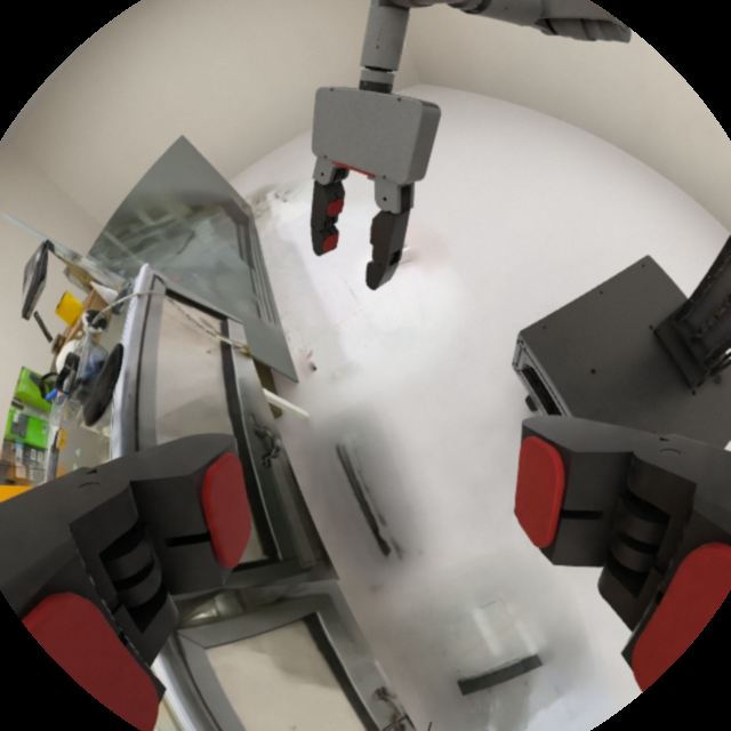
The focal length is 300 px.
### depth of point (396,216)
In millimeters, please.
About 357 millimeters.

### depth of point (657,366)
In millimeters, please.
About 422 millimeters.

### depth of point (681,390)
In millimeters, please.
About 377 millimeters.

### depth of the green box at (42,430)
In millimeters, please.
About 426 millimeters.

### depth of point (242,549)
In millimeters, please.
About 79 millimeters.

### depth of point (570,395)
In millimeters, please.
About 489 millimeters.

